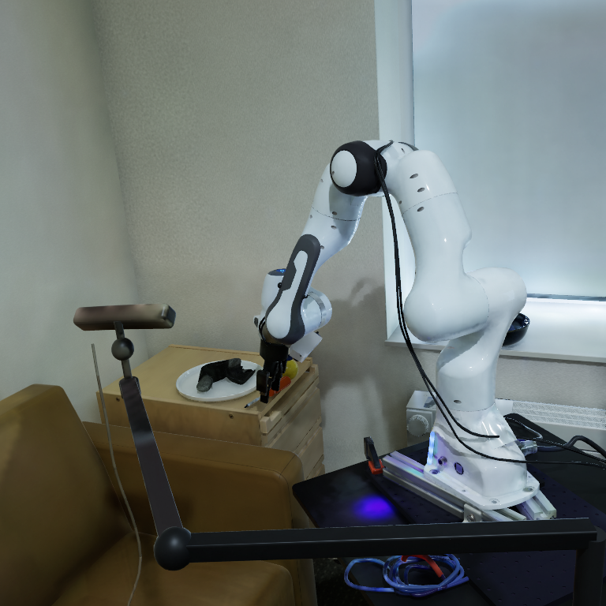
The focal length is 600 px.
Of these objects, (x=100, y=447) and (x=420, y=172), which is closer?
(x=420, y=172)

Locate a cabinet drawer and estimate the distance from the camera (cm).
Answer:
(308, 456), 189.5 cm

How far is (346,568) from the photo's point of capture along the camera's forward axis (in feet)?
3.333

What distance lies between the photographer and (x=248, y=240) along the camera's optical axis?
2005mm

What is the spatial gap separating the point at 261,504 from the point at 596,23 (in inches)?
65.48

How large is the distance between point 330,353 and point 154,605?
0.945 metres

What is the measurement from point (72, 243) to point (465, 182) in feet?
4.349

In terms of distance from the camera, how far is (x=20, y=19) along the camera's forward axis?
172.0 centimetres

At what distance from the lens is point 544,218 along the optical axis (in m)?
1.995

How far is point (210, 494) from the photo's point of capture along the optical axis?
1.489 m

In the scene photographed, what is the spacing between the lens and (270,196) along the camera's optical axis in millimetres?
1927

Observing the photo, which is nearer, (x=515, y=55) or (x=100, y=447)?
(x=100, y=447)

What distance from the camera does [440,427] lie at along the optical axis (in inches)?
45.15

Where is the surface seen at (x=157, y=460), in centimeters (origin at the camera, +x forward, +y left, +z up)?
(68.5, 16.6, -17.9)

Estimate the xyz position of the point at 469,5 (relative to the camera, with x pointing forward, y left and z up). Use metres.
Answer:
(1.894, -0.526, 0.936)

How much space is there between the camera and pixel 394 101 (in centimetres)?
187.1

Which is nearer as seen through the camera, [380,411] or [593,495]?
[593,495]

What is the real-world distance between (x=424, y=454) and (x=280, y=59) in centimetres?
119.8
